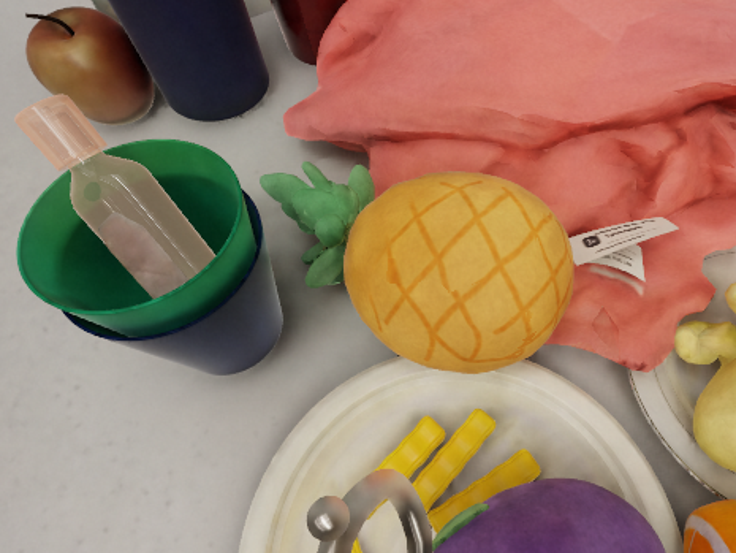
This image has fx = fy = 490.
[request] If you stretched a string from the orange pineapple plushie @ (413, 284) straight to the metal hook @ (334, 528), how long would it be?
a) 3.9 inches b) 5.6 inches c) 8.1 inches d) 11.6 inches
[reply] b)
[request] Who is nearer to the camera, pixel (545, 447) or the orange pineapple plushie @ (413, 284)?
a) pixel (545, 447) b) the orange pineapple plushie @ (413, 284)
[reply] b)
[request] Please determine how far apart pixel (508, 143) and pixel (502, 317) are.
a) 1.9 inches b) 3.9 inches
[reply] b)
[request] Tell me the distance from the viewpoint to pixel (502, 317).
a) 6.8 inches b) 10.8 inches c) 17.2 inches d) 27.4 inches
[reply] a)
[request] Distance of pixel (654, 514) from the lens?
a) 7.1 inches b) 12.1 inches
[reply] a)
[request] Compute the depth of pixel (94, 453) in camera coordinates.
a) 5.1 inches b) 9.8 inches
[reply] b)
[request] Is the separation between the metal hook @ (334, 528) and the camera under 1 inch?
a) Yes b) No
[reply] b)
